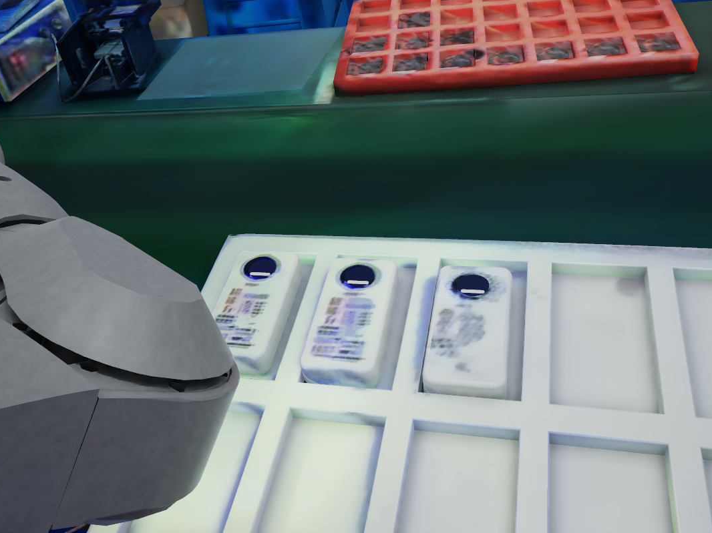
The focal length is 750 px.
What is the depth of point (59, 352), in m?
0.317
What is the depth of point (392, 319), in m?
0.741
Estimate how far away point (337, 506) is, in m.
0.598
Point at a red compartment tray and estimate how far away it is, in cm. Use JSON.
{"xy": [510, 30], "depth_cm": 115.5}
